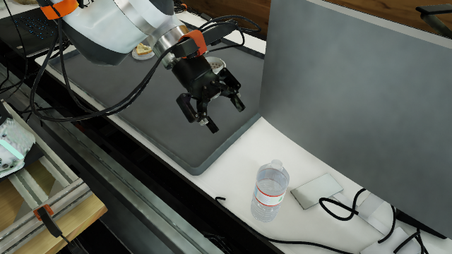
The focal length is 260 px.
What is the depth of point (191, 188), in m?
1.489
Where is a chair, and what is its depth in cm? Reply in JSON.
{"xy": [444, 32], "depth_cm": 149.2}
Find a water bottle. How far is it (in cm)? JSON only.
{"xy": [274, 177], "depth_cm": 48.5}
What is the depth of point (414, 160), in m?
0.436
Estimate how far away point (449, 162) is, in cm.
39.9
